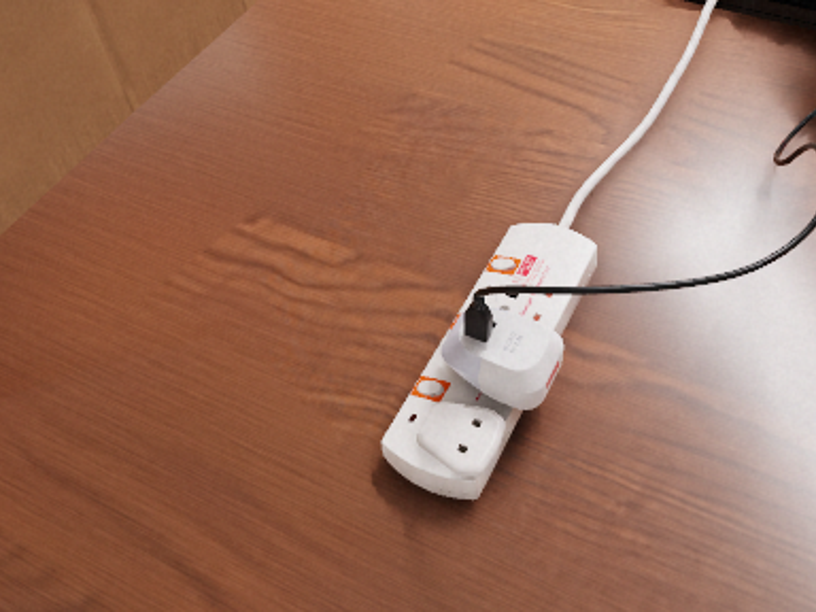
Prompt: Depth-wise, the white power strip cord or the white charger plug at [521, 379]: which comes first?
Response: The white charger plug

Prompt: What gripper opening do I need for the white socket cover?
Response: About 4.6 centimeters

